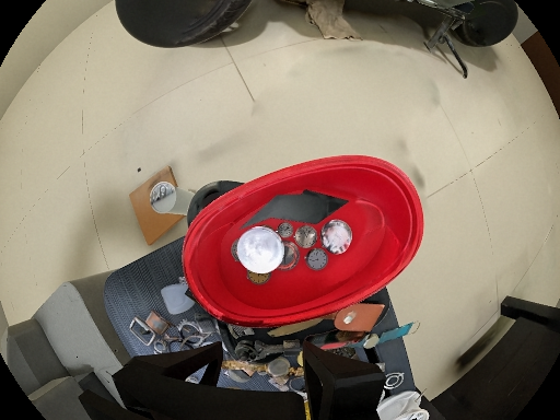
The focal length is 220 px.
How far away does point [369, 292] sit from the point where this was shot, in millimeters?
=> 168 millimeters
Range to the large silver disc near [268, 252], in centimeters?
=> 20.2 centimeters
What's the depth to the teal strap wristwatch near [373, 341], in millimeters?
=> 229 millimeters
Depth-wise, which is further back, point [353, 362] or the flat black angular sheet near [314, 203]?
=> the flat black angular sheet near [314, 203]
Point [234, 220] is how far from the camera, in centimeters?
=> 22.4 centimeters
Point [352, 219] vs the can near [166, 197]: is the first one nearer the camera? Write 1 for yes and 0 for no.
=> 1
